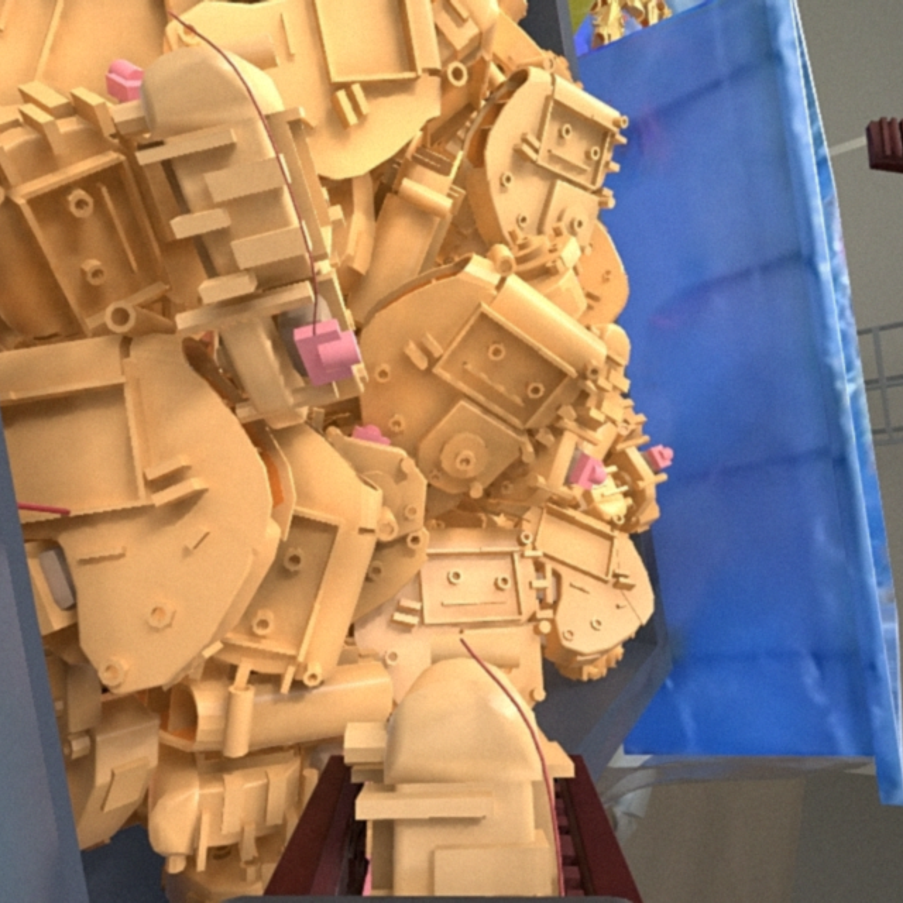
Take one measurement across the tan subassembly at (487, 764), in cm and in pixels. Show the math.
Actual size: about 3.0 cm
Edges: (347, 764), (574, 764)
Size in pixels = 574 - 347 = 227 px
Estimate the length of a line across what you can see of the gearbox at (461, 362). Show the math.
Actual size: about 7.7 cm
Edges: (389, 292), (548, 447)
Size in pixels = sqrt((548 - 389)^2 + (447 - 292)^2) = 222 px
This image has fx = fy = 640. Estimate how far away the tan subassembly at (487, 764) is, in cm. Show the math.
Depth = focal length * actual size / size in pixels = 640 * 3.0 / 227 = 8.5 cm
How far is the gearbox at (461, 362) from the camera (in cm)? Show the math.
Depth = focal length * actual size / size in pixels = 640 * 7.7 / 222 = 22.2 cm
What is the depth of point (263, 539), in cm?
13.9
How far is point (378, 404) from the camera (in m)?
0.22
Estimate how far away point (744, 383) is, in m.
0.41
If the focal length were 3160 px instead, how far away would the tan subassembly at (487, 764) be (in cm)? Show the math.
Depth = focal length * actual size / size in pixels = 3160 * 3.0 / 227 = 41.8 cm
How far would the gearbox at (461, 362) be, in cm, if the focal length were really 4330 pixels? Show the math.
Depth = focal length * actual size / size in pixels = 4330 * 7.7 / 222 = 150.2 cm
